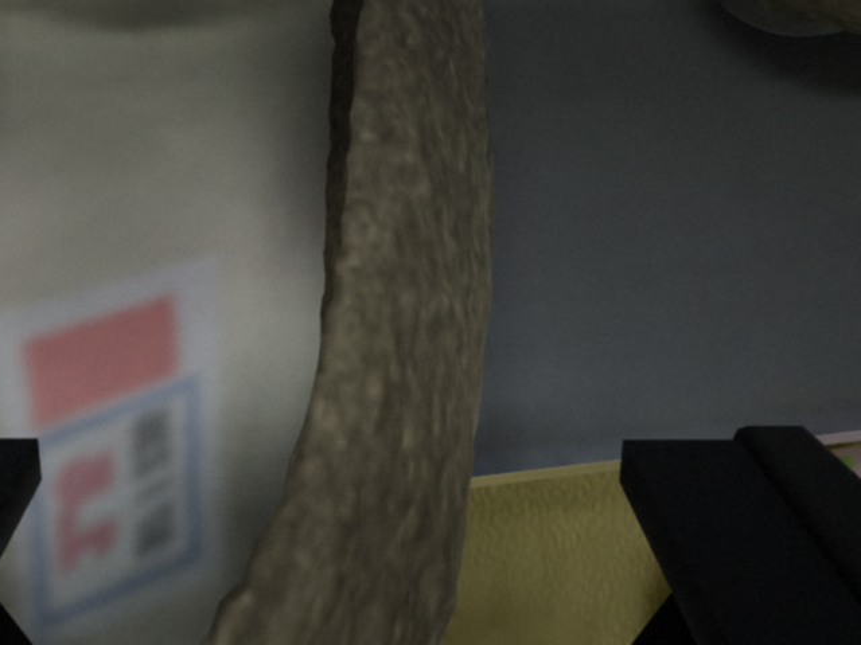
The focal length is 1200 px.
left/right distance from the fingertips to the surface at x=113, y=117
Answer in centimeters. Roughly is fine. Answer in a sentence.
The lateral move that lines the hand up with the surface at x=113, y=117 is 3 cm left.
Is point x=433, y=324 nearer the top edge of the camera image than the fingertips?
Yes.
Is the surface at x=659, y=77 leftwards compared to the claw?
No.
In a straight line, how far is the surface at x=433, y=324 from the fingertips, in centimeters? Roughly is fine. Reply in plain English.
Straight-line range from the fingertips to the surface at x=433, y=324: 4 cm.
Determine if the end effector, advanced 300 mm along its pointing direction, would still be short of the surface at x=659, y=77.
No.
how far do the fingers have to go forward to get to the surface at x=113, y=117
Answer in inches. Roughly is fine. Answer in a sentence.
Projected onto the approach axis, the distance from the fingertips to the surface at x=113, y=117 comes to 4 in.
